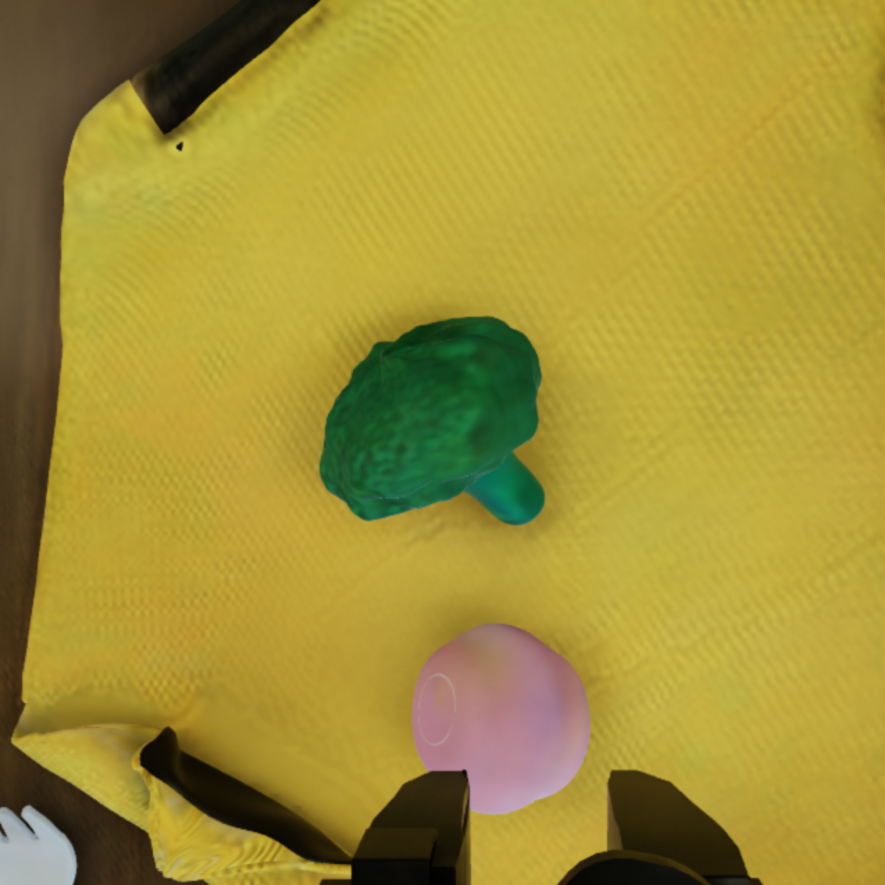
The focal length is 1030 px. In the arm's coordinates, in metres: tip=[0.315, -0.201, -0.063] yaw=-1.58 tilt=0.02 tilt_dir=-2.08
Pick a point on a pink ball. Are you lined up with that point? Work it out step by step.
Pink ball: at (486, 702)
Spot straight below the gripper: (534, 782)
Offset right in the picture ≈ -0.010 m
Offset up in the picture ≈ 0.018 m
Picture right, in the arm's axes = (cos(yaw), sin(yaw)) = (cos(-1.58), sin(-1.58)) = (-0.009, -1.000)
Picture up, in the arm's axes = (-sin(yaw), cos(yaw)) = (1.000, -0.009)
Move = offset right × picture right + offset up × picture up = -0.010 × (-0.009, -1.000) + 0.018 × (1.000, -0.009) = (0.018, 0.010) m
Goal = tip + move = (0.315, -0.201) + (0.018, 0.010) = (0.333, -0.191) m
Length of the move = √(0.018² + 0.010²) = 0.021 m
Lined up (within 0.02 m)? 0.021 ≥ 0.02, so no
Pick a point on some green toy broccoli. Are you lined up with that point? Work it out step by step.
Green toy broccoli: at (416, 434)
Spot straight below the gripper: (534, 782)
Offset right in the picture ≈ -0.025 m
Offset up in the picture ≈ 0.076 m
Picture right, in the arm's axes = (cos(yaw), sin(yaw)) = (cos(-1.58), sin(-1.58)) = (-0.009, -1.000)
Picture up, in the arm's axes = (-sin(yaw), cos(yaw)) = (1.000, -0.009)
Move = offset right × picture right + offset up × picture up = -0.025 × (-0.009, -1.000) + 0.076 × (1.000, -0.009) = (0.076, 0.024) m
Goal = tip + move = (0.315, -0.201) + (0.076, 0.024) = (0.391, -0.177) m
Length of the move = √(0.076² + 0.024²) = 0.080 m
Lined up (within 0.02 m)? 0.080 ≥ 0.02, so no
